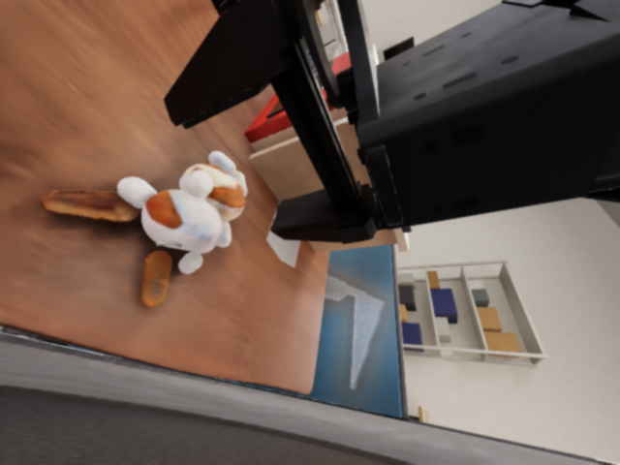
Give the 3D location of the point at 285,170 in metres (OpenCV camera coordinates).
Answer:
(-0.020, -0.051, 0.177)

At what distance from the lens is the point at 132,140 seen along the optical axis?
103 millimetres

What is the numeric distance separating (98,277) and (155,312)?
27 millimetres

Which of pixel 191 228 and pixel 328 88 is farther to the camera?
pixel 191 228

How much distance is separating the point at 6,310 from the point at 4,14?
3.86 inches

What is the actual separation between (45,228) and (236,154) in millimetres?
113

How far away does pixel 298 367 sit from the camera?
197 mm

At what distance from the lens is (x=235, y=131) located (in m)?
0.17

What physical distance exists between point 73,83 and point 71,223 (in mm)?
56

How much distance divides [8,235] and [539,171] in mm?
139

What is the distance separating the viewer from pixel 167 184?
0.11 m

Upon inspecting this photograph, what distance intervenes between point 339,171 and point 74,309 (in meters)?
0.11

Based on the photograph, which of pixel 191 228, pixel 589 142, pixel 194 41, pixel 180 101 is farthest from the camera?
pixel 194 41

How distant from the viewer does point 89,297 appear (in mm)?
82

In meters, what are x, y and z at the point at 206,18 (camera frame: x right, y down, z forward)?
(-0.075, -0.155, 0.158)

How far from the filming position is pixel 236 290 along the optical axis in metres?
0.15

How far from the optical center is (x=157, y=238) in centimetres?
9.2

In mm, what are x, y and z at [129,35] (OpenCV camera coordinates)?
(-90, -98, 108)

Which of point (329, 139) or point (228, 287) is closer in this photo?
point (329, 139)

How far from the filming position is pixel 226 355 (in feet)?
0.43

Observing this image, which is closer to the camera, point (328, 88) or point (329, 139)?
point (328, 88)

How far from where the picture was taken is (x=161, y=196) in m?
0.09

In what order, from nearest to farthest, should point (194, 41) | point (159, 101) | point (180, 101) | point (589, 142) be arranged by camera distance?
point (589, 142), point (180, 101), point (159, 101), point (194, 41)
